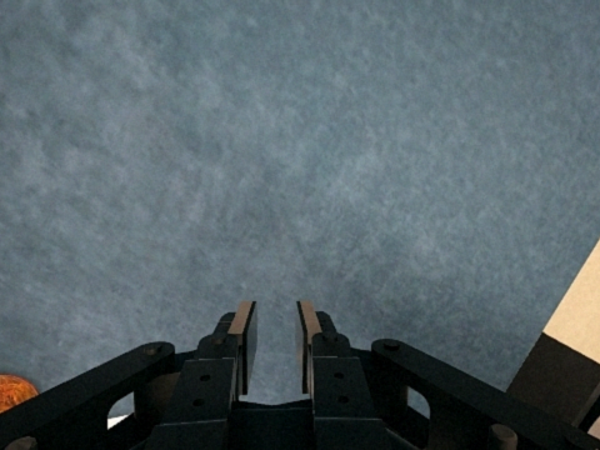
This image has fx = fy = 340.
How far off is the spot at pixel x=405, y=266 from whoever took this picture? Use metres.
It's 0.39 metres away.

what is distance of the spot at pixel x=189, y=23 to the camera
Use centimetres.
It's 35 centimetres away.

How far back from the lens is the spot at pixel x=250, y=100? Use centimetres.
Maybe 36 centimetres.

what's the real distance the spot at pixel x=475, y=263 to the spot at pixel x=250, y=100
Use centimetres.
I'd say 31 centimetres.

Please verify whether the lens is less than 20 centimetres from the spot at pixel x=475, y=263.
No

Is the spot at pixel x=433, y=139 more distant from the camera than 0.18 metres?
Yes

